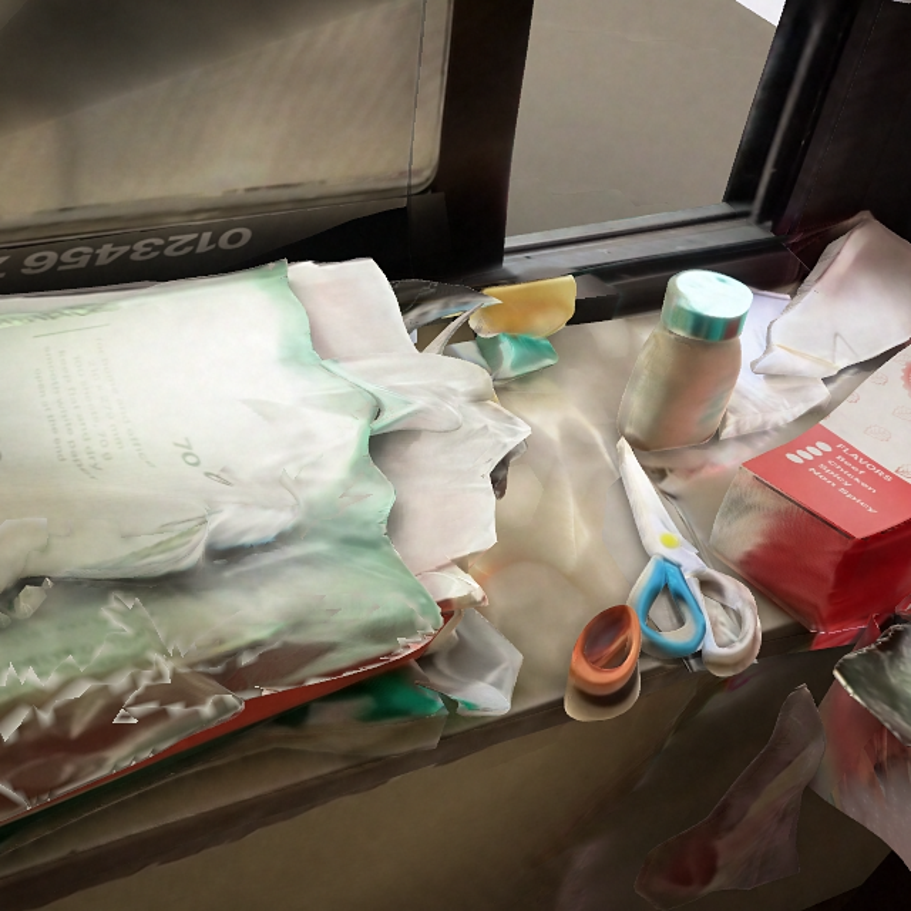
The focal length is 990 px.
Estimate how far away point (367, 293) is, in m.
0.484
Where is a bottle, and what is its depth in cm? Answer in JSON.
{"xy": [671, 370], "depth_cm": 51.3}
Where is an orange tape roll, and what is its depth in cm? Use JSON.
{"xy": [608, 659], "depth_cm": 44.1}
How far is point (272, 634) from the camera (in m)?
0.343
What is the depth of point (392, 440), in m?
0.405
